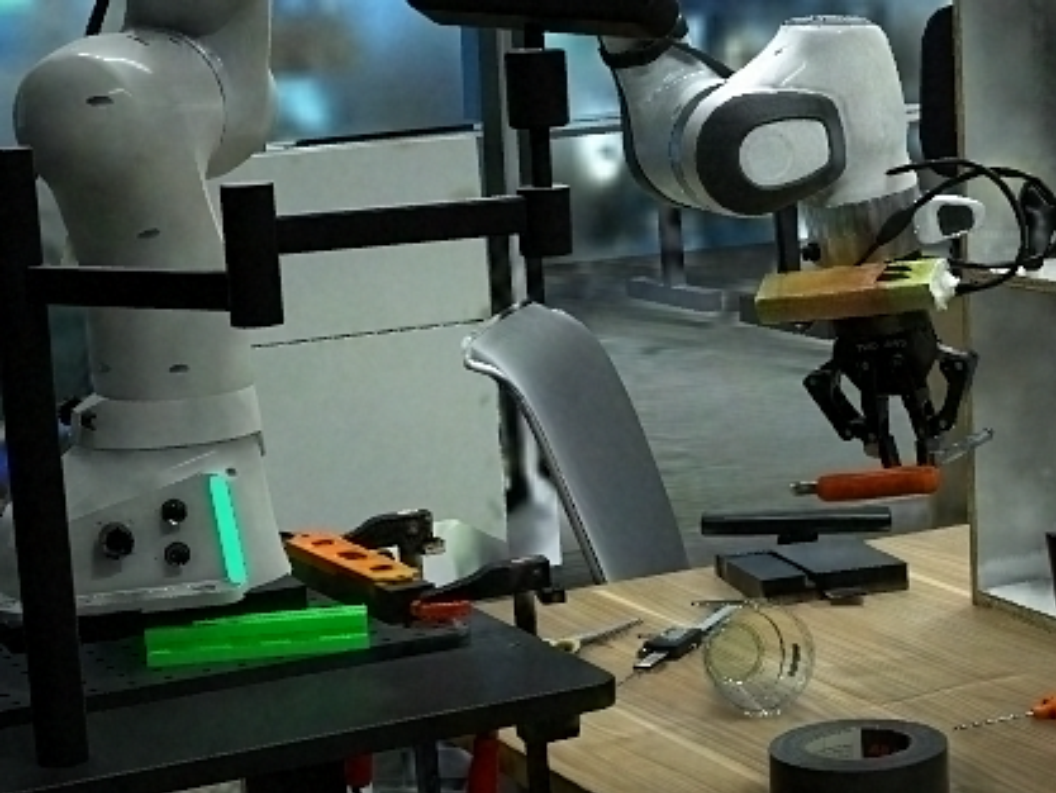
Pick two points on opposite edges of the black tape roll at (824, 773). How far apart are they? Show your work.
True span ≈ 12.6 cm
Edge pixels: (769, 779), (949, 779)
Apparent span = 949 - 769 = 180 px
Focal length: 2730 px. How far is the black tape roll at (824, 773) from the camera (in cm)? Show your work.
Distance from the camera = focal length · true span / apparent span = 2730 · 12.6 / 180 = 191.1 cm
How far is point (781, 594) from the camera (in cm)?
254.5
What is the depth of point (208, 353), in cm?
188.2
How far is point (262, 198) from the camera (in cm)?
152.3
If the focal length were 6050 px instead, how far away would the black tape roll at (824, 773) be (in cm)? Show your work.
Distance from the camera = focal length · true span / apparent span = 6050 · 12.6 / 180 = 423.5 cm
